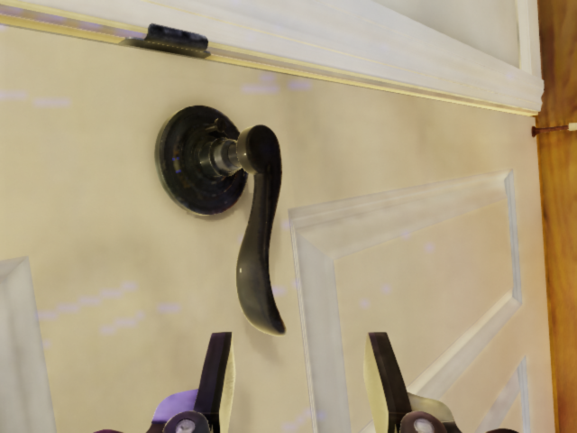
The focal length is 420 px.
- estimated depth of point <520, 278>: 787 mm
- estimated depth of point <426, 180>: 493 mm
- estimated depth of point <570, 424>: 963 mm
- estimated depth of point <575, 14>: 855 mm
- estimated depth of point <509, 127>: 764 mm
